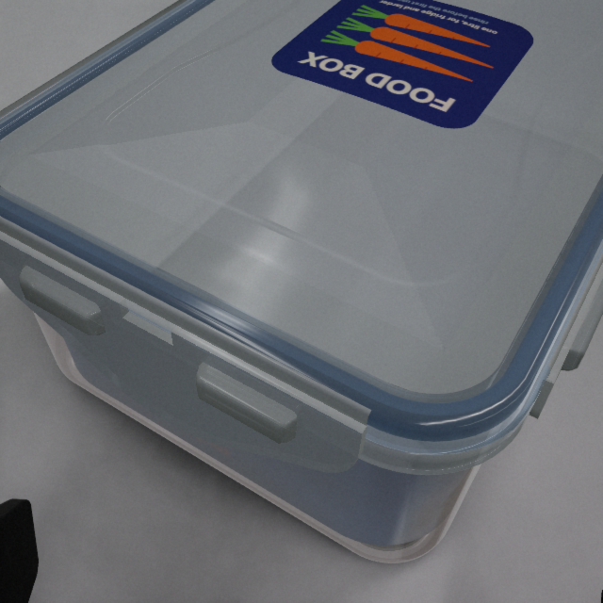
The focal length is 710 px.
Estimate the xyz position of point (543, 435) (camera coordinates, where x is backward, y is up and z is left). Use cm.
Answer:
(-18.1, -3.4, -6.2)

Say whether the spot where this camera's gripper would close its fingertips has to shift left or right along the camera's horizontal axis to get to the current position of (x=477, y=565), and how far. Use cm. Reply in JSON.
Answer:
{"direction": "right", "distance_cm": 3.6}

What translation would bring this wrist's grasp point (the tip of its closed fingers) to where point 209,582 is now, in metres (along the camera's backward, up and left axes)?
(-0.044, -0.023, 0.023)

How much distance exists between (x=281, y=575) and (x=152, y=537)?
1.20 inches

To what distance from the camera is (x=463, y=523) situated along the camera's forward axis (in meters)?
0.165

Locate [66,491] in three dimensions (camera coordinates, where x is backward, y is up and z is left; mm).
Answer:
(-168, -45, 56)

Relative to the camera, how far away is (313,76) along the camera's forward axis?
0.161 metres

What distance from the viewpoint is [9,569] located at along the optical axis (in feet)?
0.335

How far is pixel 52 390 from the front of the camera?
187mm

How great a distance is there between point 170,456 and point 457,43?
12.2 cm

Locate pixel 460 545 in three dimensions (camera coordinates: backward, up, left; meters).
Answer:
(-0.161, -0.056, -0.036)

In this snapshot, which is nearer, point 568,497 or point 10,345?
point 568,497

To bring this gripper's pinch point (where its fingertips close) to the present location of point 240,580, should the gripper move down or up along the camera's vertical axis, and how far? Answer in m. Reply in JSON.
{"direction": "down", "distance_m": 0.023}

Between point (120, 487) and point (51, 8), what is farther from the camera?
point (51, 8)

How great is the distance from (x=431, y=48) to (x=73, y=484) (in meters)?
0.135

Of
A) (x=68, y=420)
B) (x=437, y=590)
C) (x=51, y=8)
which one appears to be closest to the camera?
(x=437, y=590)

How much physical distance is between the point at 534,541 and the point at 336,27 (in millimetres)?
131

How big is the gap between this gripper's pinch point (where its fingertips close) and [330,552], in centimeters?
5.2

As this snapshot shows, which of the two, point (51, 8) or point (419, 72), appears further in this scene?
point (51, 8)

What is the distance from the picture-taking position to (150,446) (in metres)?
0.177

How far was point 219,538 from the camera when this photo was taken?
0.529ft

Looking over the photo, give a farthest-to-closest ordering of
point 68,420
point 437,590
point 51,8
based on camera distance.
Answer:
point 51,8
point 68,420
point 437,590

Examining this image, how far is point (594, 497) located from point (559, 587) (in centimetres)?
2.5

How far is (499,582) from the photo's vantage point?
0.156 meters

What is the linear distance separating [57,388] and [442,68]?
126 millimetres

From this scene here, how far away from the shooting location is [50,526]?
0.162 meters

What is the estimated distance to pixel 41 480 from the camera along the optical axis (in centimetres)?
17.0
